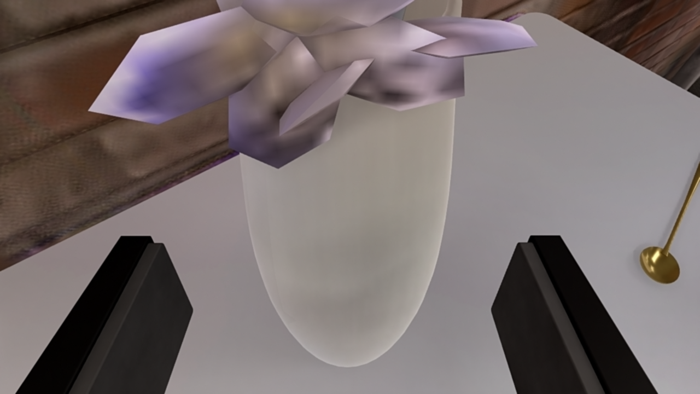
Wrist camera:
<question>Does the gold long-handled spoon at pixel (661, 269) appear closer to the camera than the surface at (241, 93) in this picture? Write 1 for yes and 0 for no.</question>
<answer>0</answer>
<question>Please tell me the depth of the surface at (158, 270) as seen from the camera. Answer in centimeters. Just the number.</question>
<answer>8.5</answer>
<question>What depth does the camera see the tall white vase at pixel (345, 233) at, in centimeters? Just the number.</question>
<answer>9.7</answer>
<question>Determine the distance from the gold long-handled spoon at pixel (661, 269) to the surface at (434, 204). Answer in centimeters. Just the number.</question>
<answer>26.1</answer>
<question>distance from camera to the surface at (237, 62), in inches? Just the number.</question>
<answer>1.0</answer>
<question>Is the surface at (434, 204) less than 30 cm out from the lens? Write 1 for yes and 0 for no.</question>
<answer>1</answer>
